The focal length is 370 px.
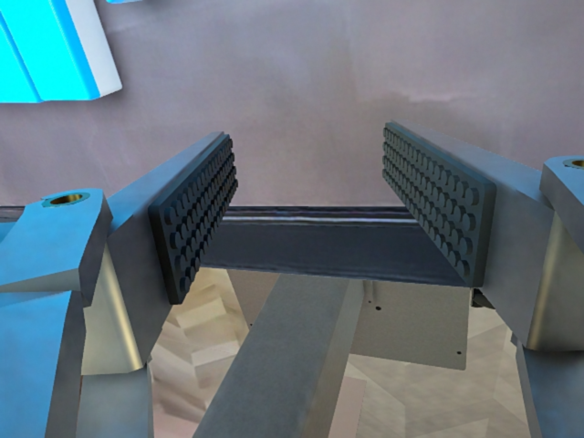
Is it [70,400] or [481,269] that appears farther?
[481,269]

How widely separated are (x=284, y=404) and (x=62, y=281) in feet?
1.663

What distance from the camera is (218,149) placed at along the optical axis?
11.1 centimetres

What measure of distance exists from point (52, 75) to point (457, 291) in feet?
2.412

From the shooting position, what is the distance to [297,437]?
1.474 feet

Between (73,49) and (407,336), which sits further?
(407,336)

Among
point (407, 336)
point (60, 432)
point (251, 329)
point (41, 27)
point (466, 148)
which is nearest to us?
point (60, 432)

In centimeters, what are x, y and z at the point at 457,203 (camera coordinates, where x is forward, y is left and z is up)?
(7.2, -3.2, 0.3)

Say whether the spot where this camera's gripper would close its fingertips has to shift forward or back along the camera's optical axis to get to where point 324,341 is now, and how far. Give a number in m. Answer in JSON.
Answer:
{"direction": "forward", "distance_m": 0.424}

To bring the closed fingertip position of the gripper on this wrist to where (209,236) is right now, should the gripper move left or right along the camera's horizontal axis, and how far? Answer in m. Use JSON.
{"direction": "left", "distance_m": 0.026}

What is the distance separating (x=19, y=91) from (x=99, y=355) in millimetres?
212

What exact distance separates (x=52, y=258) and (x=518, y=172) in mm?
68

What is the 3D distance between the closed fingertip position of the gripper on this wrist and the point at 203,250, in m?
0.063

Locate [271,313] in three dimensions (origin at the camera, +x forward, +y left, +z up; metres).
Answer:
(0.626, 0.035, -0.160)

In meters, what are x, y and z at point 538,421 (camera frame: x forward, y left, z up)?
(0.045, -0.030, -0.025)

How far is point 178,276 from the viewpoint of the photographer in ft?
0.229

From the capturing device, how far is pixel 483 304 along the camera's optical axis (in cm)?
88.6

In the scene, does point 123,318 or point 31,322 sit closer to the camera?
point 31,322

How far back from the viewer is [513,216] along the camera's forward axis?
0.056 m

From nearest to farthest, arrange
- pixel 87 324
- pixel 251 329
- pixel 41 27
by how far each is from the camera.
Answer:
1. pixel 87 324
2. pixel 41 27
3. pixel 251 329

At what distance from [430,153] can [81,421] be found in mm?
81

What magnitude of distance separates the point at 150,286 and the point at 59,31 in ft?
0.567

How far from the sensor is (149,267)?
6.2 centimetres

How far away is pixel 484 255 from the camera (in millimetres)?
65

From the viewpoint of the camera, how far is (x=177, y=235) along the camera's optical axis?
0.068 meters

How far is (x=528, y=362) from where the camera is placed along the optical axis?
5.3 centimetres

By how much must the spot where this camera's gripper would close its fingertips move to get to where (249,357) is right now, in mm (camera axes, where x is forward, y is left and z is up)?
(423, 70, -231)
